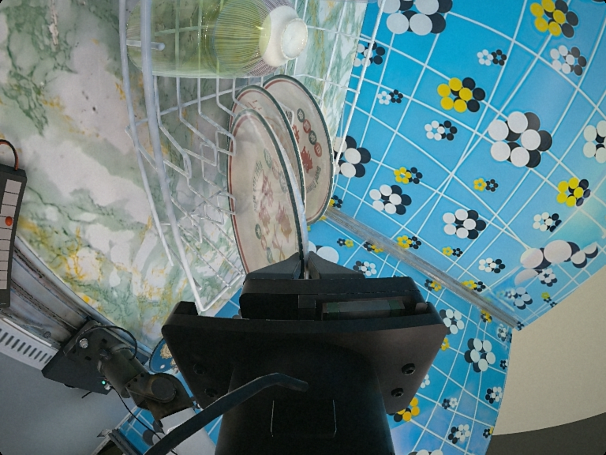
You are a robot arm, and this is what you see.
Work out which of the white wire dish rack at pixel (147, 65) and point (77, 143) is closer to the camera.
the white wire dish rack at pixel (147, 65)
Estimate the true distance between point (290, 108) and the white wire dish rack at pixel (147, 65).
227 millimeters
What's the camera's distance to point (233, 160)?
275 millimeters
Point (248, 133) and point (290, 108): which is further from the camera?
point (290, 108)
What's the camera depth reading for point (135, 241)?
285 millimeters
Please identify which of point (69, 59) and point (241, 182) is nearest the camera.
point (69, 59)
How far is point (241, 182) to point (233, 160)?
27 millimeters
